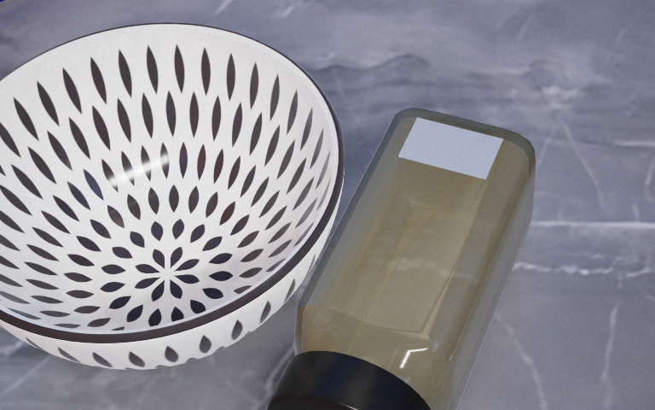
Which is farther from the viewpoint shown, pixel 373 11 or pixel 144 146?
pixel 373 11

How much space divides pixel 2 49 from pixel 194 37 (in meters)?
0.12

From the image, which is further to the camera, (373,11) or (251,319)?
(373,11)

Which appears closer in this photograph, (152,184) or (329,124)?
(329,124)

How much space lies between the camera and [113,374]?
373 mm

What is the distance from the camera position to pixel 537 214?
0.40 m

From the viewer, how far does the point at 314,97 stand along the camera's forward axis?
0.36 meters

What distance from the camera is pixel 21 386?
1.224ft

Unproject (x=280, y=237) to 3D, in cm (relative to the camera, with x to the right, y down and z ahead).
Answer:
(-1.4, 1.0, 37.8)

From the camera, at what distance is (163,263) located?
1.277 feet

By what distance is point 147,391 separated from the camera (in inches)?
14.51

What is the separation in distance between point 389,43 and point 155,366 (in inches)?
6.76

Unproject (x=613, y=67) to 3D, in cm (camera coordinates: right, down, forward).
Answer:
(9.9, -4.8, 43.9)

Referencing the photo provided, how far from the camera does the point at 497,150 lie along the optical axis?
0.36 metres

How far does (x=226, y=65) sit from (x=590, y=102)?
0.13m

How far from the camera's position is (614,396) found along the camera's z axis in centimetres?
35.7

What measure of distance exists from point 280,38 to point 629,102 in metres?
0.13
